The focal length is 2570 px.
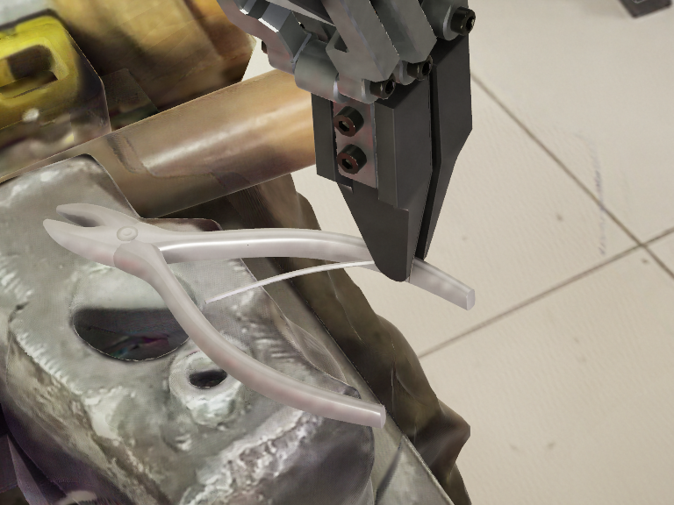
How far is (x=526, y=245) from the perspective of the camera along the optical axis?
1.896 metres

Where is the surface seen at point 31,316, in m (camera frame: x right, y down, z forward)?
(-0.071, 0.015, 0.598)

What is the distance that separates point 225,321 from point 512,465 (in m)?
1.178

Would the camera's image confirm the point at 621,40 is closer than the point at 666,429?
No

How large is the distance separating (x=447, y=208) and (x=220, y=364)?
1.396 metres

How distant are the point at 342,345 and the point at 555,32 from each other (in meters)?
1.290

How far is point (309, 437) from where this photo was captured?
0.568 metres

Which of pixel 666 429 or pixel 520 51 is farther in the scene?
pixel 520 51

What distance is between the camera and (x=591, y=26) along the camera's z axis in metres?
2.064

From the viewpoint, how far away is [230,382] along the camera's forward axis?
565mm

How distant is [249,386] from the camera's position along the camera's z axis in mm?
534

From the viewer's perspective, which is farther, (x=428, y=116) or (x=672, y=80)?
(x=672, y=80)

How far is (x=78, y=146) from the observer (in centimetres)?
69.2

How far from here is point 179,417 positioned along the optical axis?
0.569 m

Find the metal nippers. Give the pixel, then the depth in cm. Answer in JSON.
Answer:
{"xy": [137, 239], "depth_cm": 56.0}

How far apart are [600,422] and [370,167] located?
1277 mm

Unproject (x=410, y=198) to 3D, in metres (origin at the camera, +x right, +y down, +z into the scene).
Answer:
(0.015, -0.011, 0.521)

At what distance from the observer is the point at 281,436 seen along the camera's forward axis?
0.564 meters
